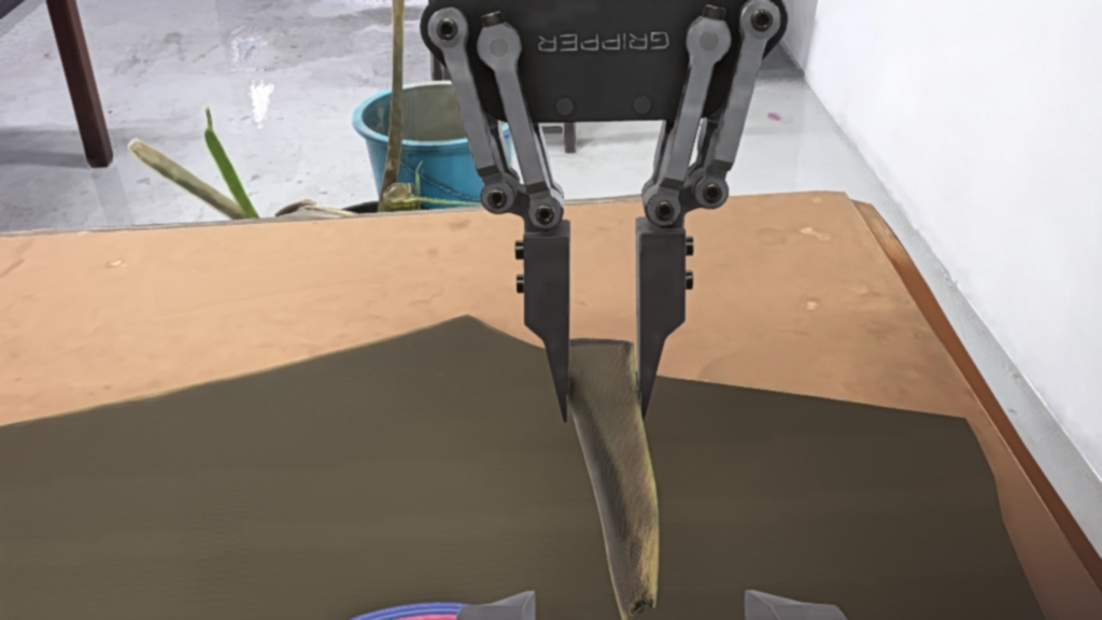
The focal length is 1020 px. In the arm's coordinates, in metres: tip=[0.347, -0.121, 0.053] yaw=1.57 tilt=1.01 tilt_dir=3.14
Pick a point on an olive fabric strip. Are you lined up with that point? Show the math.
Olive fabric strip: at (592, 393)
Where the gripper would land, going straight down: below the picture
Offset right in the picture ≈ -0.009 m
Offset up in the picture ≈ 0.079 m
Picture right, in the arm's axes = (cos(yaw), sin(yaw)) = (cos(1.57), sin(1.57)) = (0.001, 1.000)
Picture up, in the arm's axes = (-sin(yaw), cos(yaw)) = (-1.000, 0.001)
Move = offset right * picture right + offset up * picture up = -0.009 * (0.001, 1.000) + 0.079 * (-1.000, 0.001) = (-0.079, -0.009) m
Goal = tip + move = (0.347, -0.121) + (-0.079, -0.009) = (0.268, -0.130) m
Distance to move = sqrt((-0.079)^2 + (-0.009)^2) = 0.080 m
Lined up (within 0.02 m)? 0.080 >= 0.02, so no
